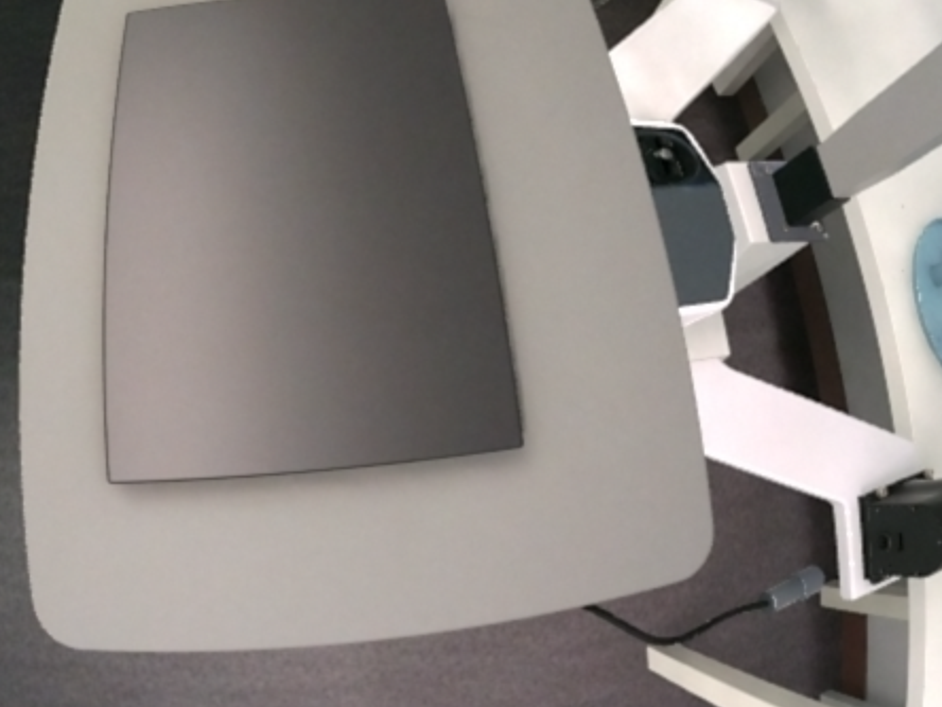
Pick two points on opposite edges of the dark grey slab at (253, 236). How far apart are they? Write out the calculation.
Actual span ≈ 22.9 cm
Edges: (103, 249), (489, 217)
Span in pixels = √((489 - 103)² + (249 - 217)²) = 387 px
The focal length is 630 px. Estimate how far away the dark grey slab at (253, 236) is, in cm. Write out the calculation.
Depth = focal length · actual span / span in pixels = 630 · 22.9 / 387 = 37.3 cm
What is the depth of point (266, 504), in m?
0.333
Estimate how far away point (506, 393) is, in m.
0.340
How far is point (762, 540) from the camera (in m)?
1.121
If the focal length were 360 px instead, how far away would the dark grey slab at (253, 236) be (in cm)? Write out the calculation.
Depth = focal length · actual span / span in pixels = 360 · 22.9 / 387 = 21.3 cm
